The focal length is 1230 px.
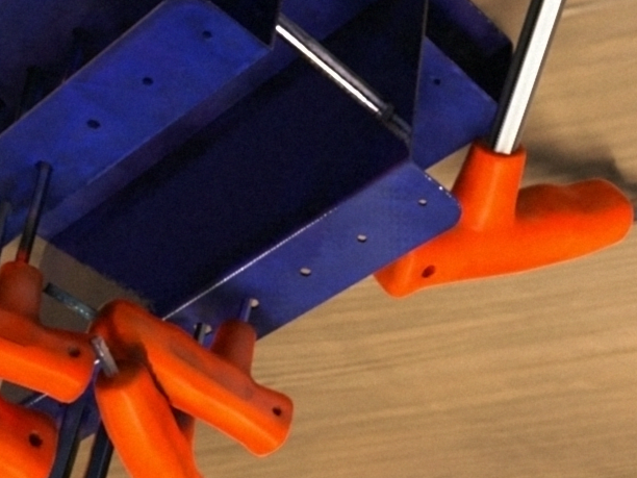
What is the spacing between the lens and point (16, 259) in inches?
11.81

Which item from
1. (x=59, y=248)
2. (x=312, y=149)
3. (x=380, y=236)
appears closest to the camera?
(x=380, y=236)

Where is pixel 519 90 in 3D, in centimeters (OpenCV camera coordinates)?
(5.5, -4.1, 33.4)

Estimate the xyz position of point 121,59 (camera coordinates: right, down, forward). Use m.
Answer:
(-0.044, -0.041, 0.286)

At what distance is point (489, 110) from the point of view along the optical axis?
13.56 inches

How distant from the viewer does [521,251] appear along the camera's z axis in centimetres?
36.8

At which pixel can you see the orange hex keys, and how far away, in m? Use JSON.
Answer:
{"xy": [18, 460], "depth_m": 0.290}

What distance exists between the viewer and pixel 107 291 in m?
0.397

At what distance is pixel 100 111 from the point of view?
0.300 m

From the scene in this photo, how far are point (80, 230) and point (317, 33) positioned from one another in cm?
12.4

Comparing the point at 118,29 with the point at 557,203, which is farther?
the point at 557,203

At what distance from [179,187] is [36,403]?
0.082 meters

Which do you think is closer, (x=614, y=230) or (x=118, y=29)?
(x=118, y=29)

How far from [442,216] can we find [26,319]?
0.338 ft

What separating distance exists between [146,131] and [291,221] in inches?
1.84

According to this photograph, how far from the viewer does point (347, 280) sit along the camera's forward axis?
0.334m

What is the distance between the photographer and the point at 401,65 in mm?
329

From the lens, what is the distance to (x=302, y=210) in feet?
1.066
